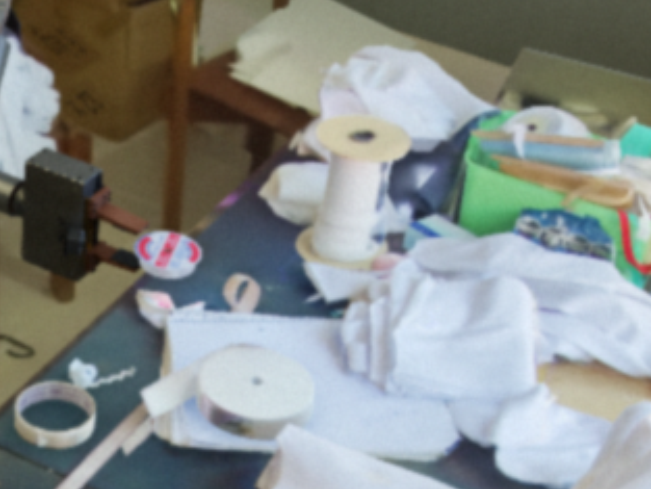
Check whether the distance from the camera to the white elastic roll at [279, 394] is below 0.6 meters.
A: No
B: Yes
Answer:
A
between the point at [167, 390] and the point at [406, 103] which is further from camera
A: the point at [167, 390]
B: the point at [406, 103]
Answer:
B
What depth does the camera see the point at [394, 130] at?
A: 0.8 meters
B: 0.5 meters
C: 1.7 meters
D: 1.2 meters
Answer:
C
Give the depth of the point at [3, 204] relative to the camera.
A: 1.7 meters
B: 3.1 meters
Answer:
A
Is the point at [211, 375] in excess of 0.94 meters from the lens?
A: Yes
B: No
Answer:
A
